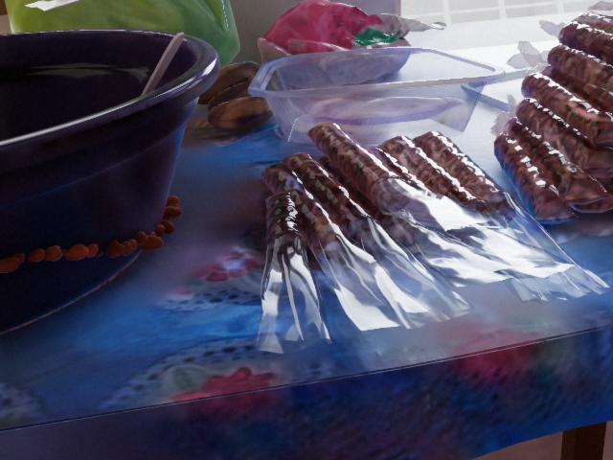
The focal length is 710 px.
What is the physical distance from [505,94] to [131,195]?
1.317 feet

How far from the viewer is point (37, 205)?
301 millimetres

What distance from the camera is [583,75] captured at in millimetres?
439

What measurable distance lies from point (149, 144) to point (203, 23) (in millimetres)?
355

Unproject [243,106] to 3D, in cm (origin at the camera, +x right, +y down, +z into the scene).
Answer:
(-5.4, -10.5, 60.9)

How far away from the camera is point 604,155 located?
385mm

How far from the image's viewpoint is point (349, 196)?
15.70 inches

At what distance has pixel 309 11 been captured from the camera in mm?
732

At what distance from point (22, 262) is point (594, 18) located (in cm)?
37.8

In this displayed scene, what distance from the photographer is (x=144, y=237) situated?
1.242 feet

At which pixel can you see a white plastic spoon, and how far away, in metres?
[157,71], 0.336 metres

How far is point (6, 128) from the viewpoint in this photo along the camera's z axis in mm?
541

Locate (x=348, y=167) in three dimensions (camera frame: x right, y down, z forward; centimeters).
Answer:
(2.4, -3.6, 41.4)

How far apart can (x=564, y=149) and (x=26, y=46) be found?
1.290 ft

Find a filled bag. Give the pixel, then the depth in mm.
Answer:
(401,267), 328 mm

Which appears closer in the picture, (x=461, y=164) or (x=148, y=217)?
(x=148, y=217)

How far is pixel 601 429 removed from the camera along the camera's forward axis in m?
1.022

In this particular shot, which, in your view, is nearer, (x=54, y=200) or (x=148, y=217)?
(x=54, y=200)

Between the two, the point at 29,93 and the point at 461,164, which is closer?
the point at 461,164
